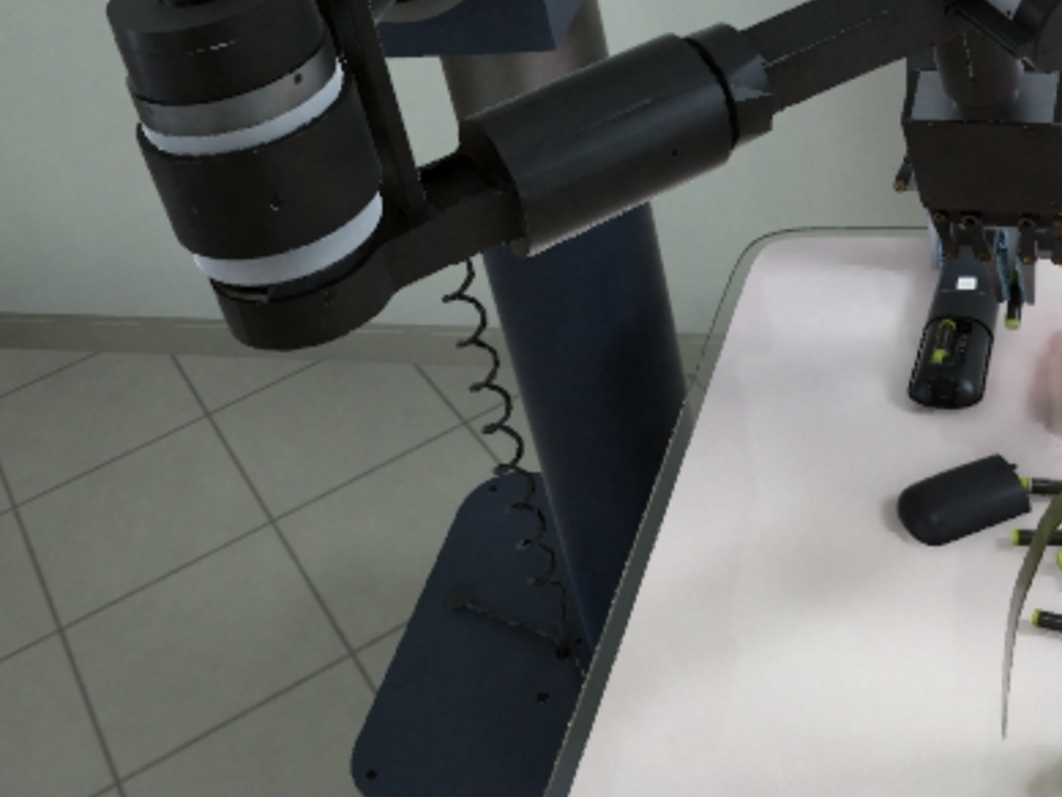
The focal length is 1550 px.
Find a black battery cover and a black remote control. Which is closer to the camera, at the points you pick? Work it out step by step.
Black battery cover: at (965, 492), depth ≈ 98.1 cm
Black remote control: at (970, 282), depth ≈ 115.5 cm
Compare the depths: 98.1 < 115.5
Closer: black battery cover
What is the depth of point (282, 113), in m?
0.567
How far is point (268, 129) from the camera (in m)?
0.567
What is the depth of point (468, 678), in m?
1.659
